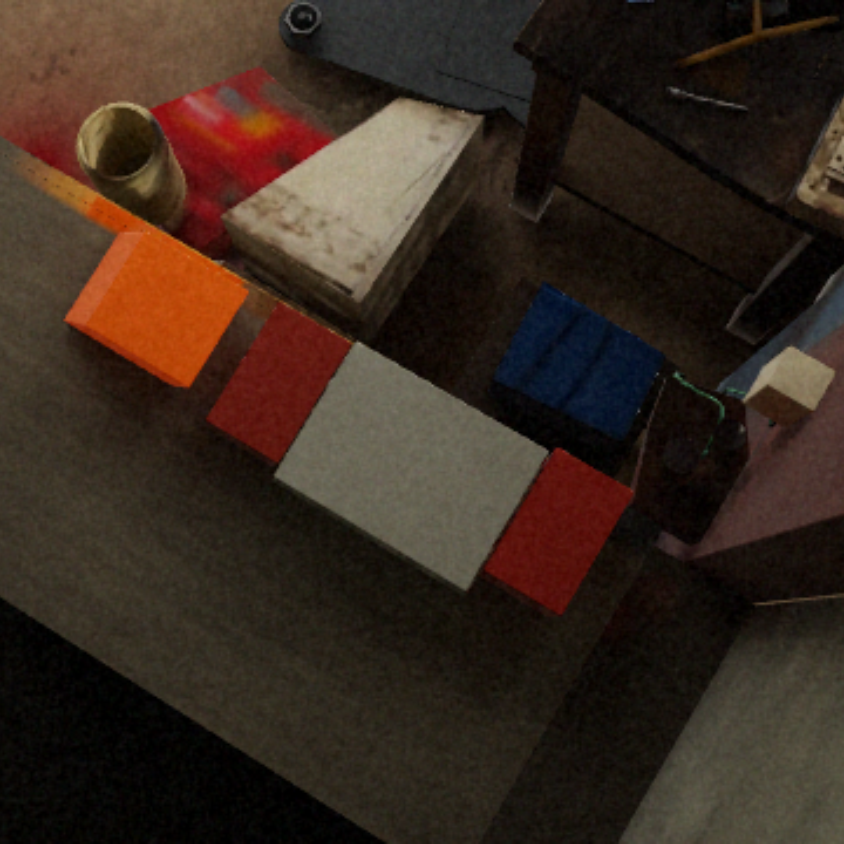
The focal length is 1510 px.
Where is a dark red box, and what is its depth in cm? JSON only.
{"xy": [244, 416], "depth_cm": 159.0}
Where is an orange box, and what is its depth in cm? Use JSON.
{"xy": [155, 334], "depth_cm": 160.5}
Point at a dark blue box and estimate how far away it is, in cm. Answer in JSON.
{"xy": [573, 369], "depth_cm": 190.0}
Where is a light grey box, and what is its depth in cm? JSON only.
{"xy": [427, 470], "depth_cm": 155.3}
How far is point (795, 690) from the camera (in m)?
1.264
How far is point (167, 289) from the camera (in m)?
1.611
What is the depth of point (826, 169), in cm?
174.2
